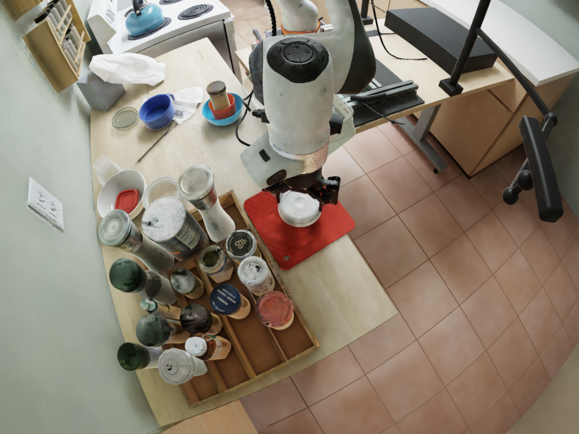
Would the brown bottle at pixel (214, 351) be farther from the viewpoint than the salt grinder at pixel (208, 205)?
No
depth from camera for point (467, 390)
44.5 inches
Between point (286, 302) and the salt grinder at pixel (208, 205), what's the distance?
8.0 inches
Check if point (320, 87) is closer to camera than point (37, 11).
Yes
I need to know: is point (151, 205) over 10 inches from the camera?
Yes
